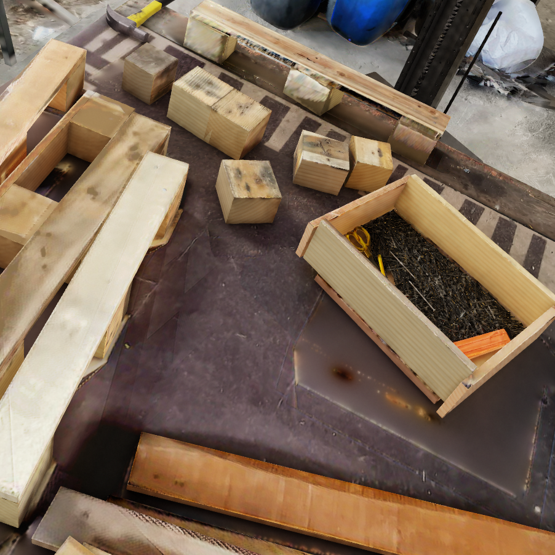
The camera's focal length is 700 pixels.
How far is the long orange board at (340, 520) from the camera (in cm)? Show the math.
Physical span ≈ 8.3 cm
Endpoints: (335, 542), (350, 482)
Span in the image = √((350 - 335)² + (542 - 482)²) = 62 px
Distance = focal length · physical span / span in the image = 700 · 8.3 / 62 = 93.7 cm
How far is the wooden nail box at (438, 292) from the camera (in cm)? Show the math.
Physical span ≈ 35.7 cm
Endpoints: (354, 200), (505, 364)
Span in the image = √((505 - 354)² + (364 - 200)²) = 223 px
Distance = focal length · physical span / span in the image = 700 · 35.7 / 223 = 112.1 cm
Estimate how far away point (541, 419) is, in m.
1.113
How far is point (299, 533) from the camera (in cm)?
90.4
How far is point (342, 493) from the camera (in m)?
0.940
